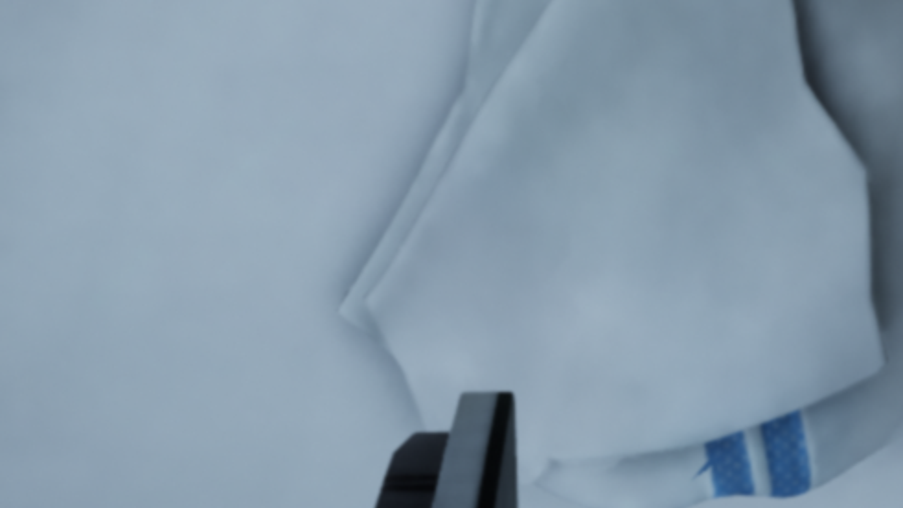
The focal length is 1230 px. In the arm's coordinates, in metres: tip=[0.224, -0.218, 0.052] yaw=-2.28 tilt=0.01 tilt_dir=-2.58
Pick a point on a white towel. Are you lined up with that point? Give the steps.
White towel: at (754, 170)
Going straight down, the gripper lands at: (732, 220)
Gap right in the image ~ 0.004 m
Gap up in the image ~ 0.010 m
Image right, in the arm's axes = (cos(yaw), sin(yaw)) = (cos(-2.28), sin(-2.28)) = (-0.651, -0.759)
Image up, in the arm's axes = (-sin(yaw), cos(yaw)) = (0.759, -0.651)
Move = gap right * image right + gap up * image up = 0.004 * (-0.651, -0.759) + 0.010 * (0.759, -0.651) = (0.005, -0.010) m
Target = tip + move = (0.224, -0.218) + (0.005, -0.010) = (0.229, -0.228) m
Length of the move = sqrt(0.005**2 + (-0.010)**2) = 0.011 m
Lined up (within 0.02 m)? 0.011 < 0.02, so yes
